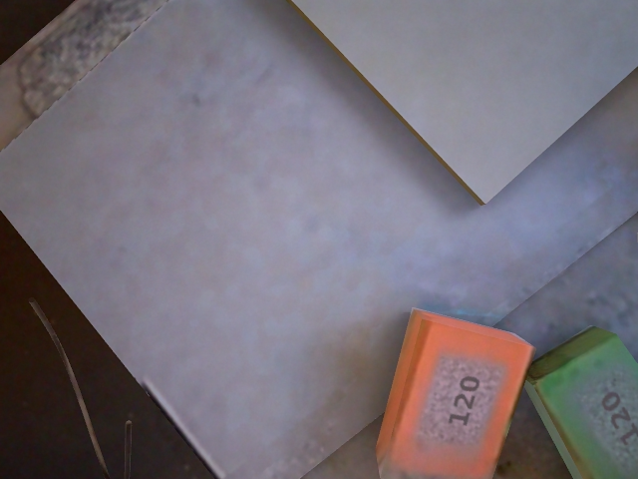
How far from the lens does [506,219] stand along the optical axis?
324mm

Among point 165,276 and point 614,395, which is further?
point 165,276

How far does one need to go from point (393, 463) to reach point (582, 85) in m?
0.24

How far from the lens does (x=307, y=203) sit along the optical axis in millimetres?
335

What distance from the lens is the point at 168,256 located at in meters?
0.34

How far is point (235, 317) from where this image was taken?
1.108 feet

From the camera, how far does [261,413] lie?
1.101ft

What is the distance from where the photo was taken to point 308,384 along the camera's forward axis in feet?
1.09

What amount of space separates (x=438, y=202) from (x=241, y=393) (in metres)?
0.17

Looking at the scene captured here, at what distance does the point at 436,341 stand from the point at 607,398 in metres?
0.10

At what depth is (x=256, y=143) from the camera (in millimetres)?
338

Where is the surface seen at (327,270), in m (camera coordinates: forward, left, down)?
(0.333, -0.005, 0.020)

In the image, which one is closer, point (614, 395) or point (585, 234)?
point (614, 395)

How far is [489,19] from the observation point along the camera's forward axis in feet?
1.03

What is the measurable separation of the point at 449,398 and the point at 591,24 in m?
0.23

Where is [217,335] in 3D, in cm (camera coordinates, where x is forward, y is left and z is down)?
(33.9, 6.5, 6.2)

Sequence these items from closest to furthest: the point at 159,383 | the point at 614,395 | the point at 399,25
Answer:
the point at 614,395
the point at 399,25
the point at 159,383
